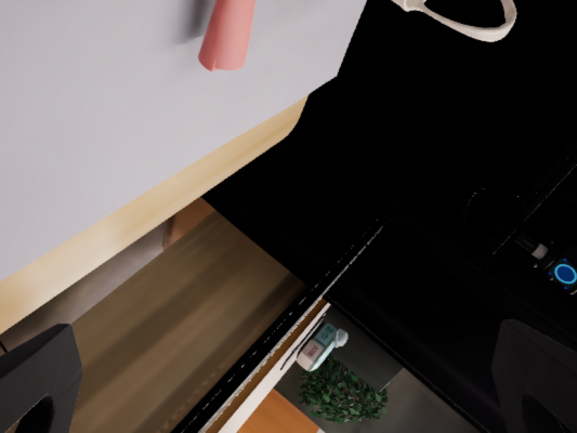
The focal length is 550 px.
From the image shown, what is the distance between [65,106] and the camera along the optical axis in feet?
0.986

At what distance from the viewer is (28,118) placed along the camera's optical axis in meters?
0.283

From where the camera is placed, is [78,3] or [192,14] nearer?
[78,3]

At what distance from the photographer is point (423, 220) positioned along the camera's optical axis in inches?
60.71

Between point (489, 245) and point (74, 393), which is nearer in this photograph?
point (74, 393)

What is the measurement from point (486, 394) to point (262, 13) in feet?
4.153

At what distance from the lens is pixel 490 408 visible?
134.2cm

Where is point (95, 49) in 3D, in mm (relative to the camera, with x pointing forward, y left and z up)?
(293, 103, 90)

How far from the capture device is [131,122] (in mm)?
364

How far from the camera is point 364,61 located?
170.2 cm

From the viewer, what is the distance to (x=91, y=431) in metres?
1.372

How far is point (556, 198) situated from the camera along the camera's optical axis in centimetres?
161.0

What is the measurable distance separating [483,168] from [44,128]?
157.6 centimetres

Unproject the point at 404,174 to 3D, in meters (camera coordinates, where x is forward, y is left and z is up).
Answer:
(1.831, -0.382, 0.138)

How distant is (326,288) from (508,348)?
49.66 inches

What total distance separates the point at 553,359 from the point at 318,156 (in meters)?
1.520

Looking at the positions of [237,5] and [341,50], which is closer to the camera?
[237,5]
